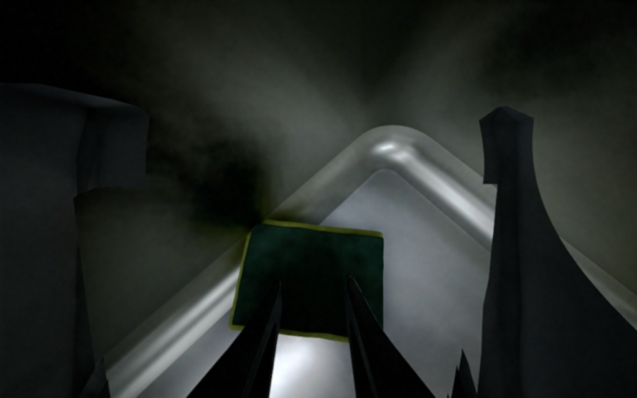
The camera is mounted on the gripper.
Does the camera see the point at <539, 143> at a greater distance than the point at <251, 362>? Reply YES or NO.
YES

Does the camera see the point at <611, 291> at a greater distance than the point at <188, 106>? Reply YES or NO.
YES

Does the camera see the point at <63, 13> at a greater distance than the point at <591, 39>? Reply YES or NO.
NO

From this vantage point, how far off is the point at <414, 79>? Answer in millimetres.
Approximately 118mm

